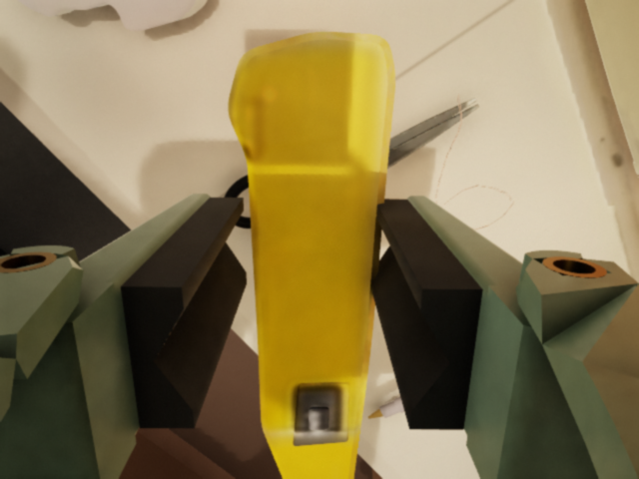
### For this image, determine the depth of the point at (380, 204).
9.8 cm

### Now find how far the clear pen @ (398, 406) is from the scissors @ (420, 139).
15.2 cm

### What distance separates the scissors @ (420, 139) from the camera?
17.7 cm

